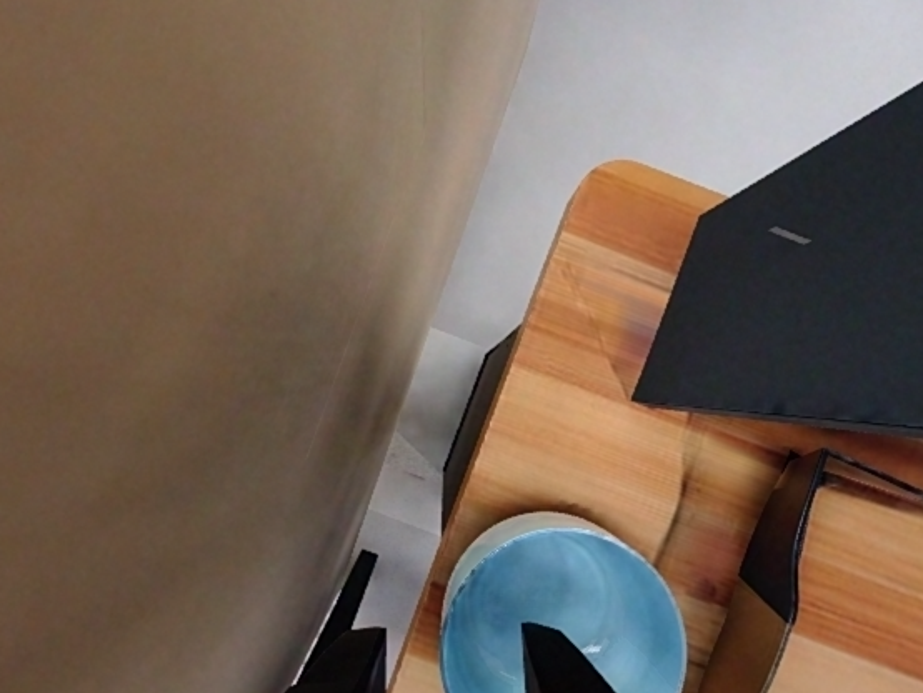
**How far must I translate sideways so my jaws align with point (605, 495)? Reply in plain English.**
It's 6.1 centimetres to the right.

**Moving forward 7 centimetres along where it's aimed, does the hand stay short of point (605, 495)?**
No

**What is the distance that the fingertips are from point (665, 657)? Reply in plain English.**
The gap is 6.8 centimetres.

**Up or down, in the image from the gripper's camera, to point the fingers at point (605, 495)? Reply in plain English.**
Should be up.

